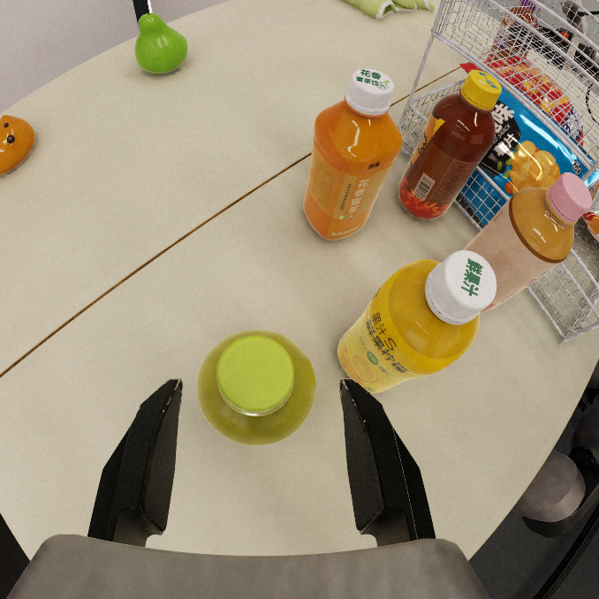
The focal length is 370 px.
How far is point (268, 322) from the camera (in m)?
0.31
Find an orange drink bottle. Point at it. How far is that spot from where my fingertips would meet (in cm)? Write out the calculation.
Where the fingertips would meet: at (261, 379), depth ≈ 12.5 cm
Orange drink bottle: at (343, 133), depth ≈ 22.9 cm
Forward = object depth − fingertip depth = 22.9 − 12.5 = 10.4 cm
Right of the fingertips ≈ 5.5 cm
Down from the fingertips ≈ -12.8 cm
Total distance = √(forward² + right² + down²) = √(10.4² + 5.5² + (-12.8)²) = 17.4 cm
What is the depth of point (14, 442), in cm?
25.6
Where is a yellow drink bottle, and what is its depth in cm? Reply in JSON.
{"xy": [395, 347], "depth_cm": 17.7}
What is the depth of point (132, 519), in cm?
7.8
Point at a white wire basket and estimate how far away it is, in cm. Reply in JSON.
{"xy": [525, 102], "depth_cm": 21.6}
